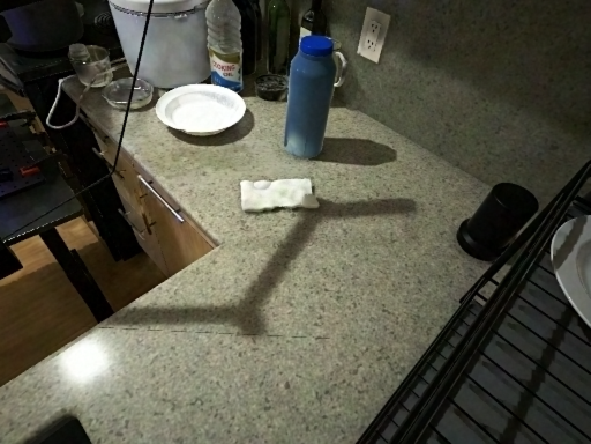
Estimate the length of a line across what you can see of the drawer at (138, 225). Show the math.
Real span ≈ 39.1 cm
Edge pixels: (116, 189), (169, 273)
Apparent span = √((169 − 116)² + (273 − 189)²) = 99 px
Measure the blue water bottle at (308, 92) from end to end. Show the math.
Real span ≈ 24.3 cm
Edge pixels: (297, 157), (315, 55)
Apparent span = √((315 − 297)² + (157 − 55)²) = 104 px
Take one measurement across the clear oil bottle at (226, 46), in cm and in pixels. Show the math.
Real span ≈ 9.6 cm
Edge pixels: (207, 47), (242, 46)
Apparent span = √((242 − 207)² + (47 − 46)²) = 35 px
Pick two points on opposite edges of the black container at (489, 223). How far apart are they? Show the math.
Real span ≈ 16.2 cm
Edge pixels: (468, 254), (525, 188)
Apparent span = √((525 − 468)² + (254 − 188)²) = 87 px
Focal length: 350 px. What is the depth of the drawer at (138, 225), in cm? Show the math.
Depth = focal length × real span ÷ apparent span = 350 × 39.1 ÷ 99 = 138.2 cm
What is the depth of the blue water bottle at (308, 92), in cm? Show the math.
Depth = focal length × real span ÷ apparent span = 350 × 24.3 ÷ 104 = 81.8 cm
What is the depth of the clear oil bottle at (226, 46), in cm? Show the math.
Depth = focal length × real span ÷ apparent span = 350 × 9.6 ÷ 35 = 96.0 cm
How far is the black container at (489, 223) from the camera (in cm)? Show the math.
Depth = focal length × real span ÷ apparent span = 350 × 16.2 ÷ 87 = 65.2 cm
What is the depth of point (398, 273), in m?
0.681
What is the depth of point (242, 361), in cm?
54.6
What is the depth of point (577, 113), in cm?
68.2
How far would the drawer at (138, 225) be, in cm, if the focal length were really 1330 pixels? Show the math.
Depth = focal length × real span ÷ apparent span = 1330 × 39.1 ÷ 99 = 525.3 cm
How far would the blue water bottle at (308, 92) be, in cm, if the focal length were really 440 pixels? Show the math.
Depth = focal length × real span ÷ apparent span = 440 × 24.3 ÷ 104 = 102.8 cm
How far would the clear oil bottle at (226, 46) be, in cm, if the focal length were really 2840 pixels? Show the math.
Depth = focal length × real span ÷ apparent span = 2840 × 9.6 ÷ 35 = 779.0 cm
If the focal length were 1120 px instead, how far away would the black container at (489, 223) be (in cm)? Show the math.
Depth = focal length × real span ÷ apparent span = 1120 × 16.2 ÷ 87 = 208.6 cm
